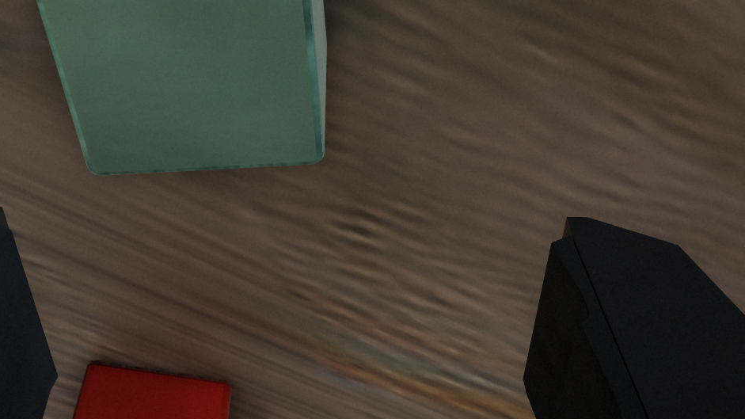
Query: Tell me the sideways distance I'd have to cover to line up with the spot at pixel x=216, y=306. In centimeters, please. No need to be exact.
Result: Left: 2cm.
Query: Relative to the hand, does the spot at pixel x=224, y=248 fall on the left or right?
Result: Left.
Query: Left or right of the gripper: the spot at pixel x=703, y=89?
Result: Right.
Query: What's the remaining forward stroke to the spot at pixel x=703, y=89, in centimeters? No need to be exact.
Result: Roughly 5cm.
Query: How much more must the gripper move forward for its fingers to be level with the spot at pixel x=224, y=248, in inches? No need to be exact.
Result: Roughly 2in.
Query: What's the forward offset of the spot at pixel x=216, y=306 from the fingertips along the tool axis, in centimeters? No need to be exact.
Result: Roughly 5cm.
